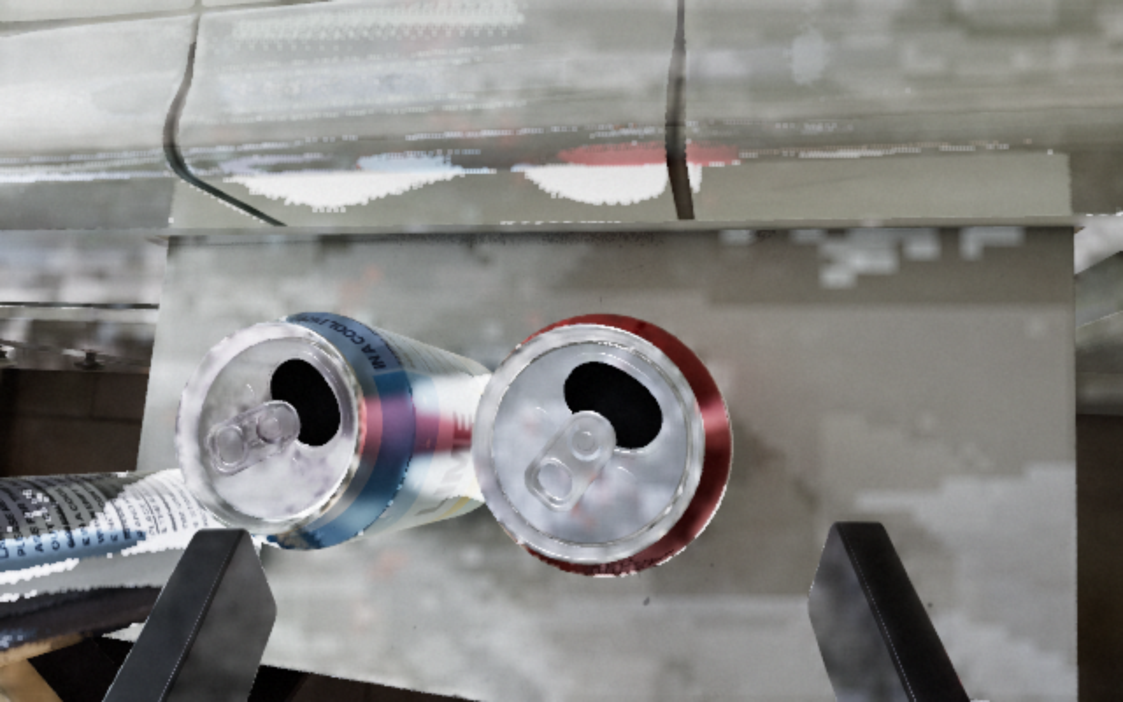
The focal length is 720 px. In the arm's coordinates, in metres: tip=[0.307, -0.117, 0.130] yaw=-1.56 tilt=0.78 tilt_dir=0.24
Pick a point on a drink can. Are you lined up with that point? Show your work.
Drink can: at (306, 455)
Spot straight below the gripper: (592, 488)
Error right in the picture ≈ -0.074 m
Error up in the picture ≈ 0.008 m
Picture right, in the arm's axes = (cos(yaw), sin(yaw)) = (cos(-1.56), sin(-1.56)) = (0.011, -1.000)
Picture up, in the arm's axes = (-sin(yaw), cos(yaw)) = (1.000, 0.011)
Move = error right · picture right + error up · picture up = -0.074 · (0.011, -1.000) + 0.008 · (1.000, 0.011) = (0.007, 0.074) m
Target = tip + move = (0.307, -0.117) + (0.007, 0.074) = (0.314, -0.043) m
Length of the move = √(0.007² + 0.074²) = 0.074 m
Lined up (within 0.02 m)? 0.074 ≥ 0.02, so no
